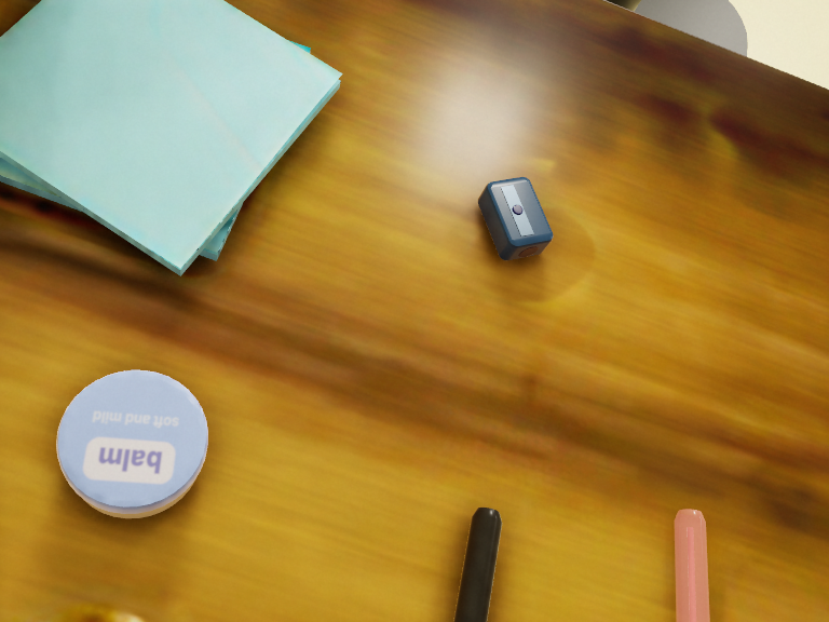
wondering how long the blue pencil sharpener is
In centimetres, please. Tell me briefly.
=> Somewhere around 2.9 cm.
Can the hand, opened 0.8 cm, get around the blue pencil sharpener? True or false?
=> False.
Depth estimate for the pink pen located at (694, 568), please. In centimetres, please. Tell me briefly.
=> Looks like 25.8 cm.
What depth would a depth sensor at the camera report for the blue pencil sharpener in centimetres? Answer in a sentence.
=> Its depth is about 29.4 cm.
